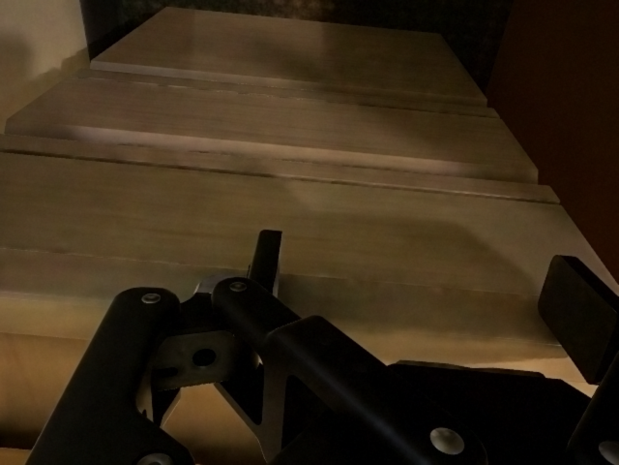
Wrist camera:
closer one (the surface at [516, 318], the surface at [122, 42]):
the surface at [516, 318]
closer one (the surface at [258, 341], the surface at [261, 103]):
the surface at [258, 341]
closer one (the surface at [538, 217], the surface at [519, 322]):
the surface at [519, 322]
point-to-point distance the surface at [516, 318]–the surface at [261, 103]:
30.7 cm
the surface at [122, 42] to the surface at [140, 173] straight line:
29.1 cm
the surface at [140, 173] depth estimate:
30.1 cm
